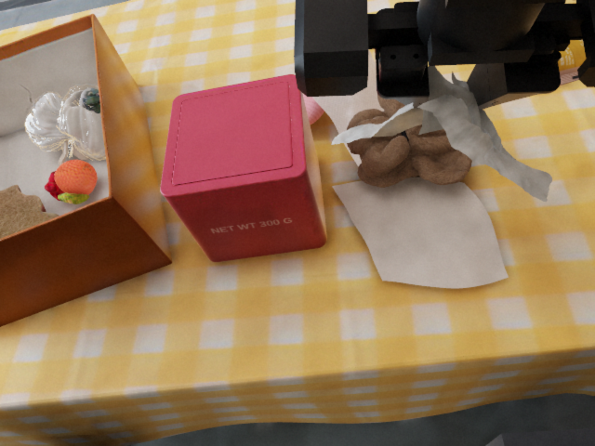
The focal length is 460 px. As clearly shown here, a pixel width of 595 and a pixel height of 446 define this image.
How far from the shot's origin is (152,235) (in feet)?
1.389

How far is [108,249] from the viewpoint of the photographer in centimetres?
40.7

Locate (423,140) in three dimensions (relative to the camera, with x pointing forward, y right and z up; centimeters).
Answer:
(42.5, 11.6, 7.6)

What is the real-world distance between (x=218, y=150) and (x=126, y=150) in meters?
0.127

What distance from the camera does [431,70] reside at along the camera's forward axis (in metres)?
0.280

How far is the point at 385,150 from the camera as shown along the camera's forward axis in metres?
0.413

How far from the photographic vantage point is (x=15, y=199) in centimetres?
48.4

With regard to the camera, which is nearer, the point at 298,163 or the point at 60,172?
the point at 298,163

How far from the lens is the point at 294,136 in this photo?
1.189 feet

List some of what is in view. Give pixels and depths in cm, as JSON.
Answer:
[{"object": "white crinkled cloth", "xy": [453, 100], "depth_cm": 26.2}, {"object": "orange fruit charm", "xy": [81, 177], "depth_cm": 49.3}, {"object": "red square tub", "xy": [223, 236], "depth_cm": 40.6}]

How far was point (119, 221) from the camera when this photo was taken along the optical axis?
1.261 ft

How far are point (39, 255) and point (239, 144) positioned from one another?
0.634ft

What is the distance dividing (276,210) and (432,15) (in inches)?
7.81

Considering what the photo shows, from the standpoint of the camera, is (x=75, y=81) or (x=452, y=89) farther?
(x=75, y=81)

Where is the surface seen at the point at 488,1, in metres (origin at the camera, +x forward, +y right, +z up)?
(0.191, 0.079, 0.092)

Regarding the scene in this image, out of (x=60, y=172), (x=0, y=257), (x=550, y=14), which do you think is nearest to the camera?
(x=550, y=14)

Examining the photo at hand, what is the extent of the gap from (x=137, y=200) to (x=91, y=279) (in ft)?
0.296

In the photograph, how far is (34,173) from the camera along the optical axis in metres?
0.558
